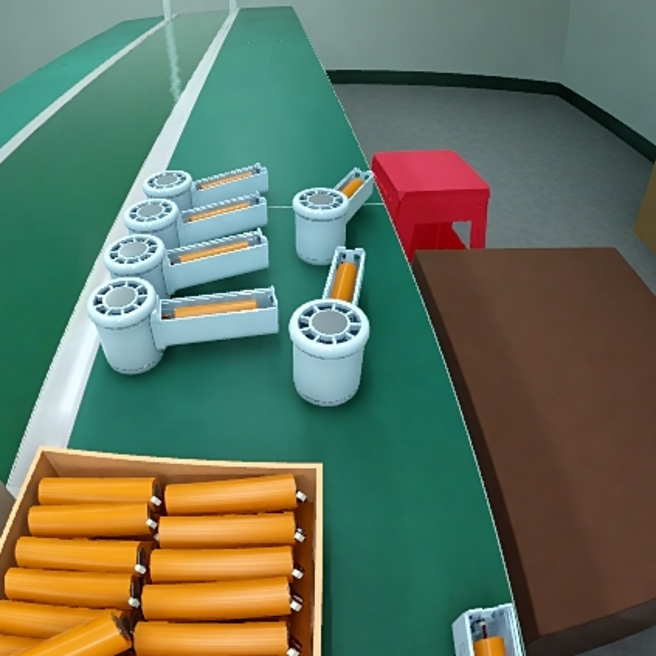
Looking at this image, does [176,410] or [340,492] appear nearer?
[340,492]

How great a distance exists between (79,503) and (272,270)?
31.8cm

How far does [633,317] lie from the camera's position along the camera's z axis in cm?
92.5

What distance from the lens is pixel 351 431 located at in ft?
1.171

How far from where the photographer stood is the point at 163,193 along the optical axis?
49.4cm

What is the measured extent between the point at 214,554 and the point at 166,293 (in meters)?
0.280

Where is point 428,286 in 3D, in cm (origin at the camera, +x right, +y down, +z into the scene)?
(20.2, -8.2, 98.6)

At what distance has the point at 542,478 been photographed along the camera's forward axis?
2.163 ft

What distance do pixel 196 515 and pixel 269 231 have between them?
377 mm

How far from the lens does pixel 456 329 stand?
88.8cm

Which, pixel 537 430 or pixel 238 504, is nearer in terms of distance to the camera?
pixel 238 504

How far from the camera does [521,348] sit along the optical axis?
85.6 cm

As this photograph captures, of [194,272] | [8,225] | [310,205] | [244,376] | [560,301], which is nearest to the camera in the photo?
[244,376]

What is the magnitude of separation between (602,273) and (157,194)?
978 millimetres

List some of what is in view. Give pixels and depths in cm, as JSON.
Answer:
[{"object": "appliance", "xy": [124, 307], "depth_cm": 35.2}]

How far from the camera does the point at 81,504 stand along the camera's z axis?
0.745 feet

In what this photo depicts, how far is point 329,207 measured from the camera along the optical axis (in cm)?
47.1

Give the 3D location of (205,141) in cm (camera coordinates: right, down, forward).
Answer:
(-19.7, -30.5, 76.3)
